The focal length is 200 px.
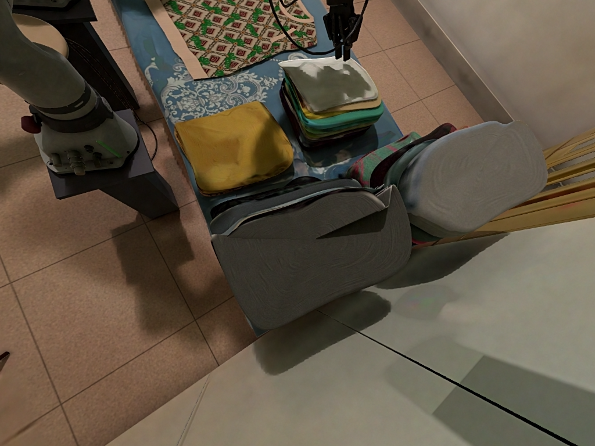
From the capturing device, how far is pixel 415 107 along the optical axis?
5.036ft

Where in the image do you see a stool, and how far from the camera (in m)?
(37,29), 0.599 m

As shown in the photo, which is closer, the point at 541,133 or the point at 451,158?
the point at 451,158

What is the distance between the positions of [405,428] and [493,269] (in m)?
0.365

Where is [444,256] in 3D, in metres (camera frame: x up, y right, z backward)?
(-0.101, 0.443, -0.613)

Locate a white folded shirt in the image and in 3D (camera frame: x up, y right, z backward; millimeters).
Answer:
[352, 82], at (474, 187, -683)

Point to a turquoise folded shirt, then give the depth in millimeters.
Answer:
(334,125), 628 millimeters

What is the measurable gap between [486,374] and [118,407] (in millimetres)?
1181

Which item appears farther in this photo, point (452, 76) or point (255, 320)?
point (452, 76)

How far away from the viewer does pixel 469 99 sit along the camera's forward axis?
5.473ft

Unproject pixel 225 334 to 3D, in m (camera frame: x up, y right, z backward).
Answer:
(-0.501, -0.321, -0.909)

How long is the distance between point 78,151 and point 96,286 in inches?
25.26

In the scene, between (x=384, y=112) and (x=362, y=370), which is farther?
(x=384, y=112)

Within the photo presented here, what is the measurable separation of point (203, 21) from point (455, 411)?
1245mm

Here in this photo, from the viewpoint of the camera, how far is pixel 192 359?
86.2 centimetres

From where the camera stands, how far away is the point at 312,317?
746 millimetres

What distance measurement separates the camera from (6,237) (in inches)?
33.00

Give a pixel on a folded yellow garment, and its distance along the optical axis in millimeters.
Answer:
[228, 161], 620 millimeters

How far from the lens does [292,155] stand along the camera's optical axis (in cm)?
65.0

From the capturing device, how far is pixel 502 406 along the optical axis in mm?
204

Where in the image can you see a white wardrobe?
[165,428]

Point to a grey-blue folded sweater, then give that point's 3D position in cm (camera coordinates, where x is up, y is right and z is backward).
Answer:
(506,168), at (11.7, 44.5, -43.1)

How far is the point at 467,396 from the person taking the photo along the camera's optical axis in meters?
0.228
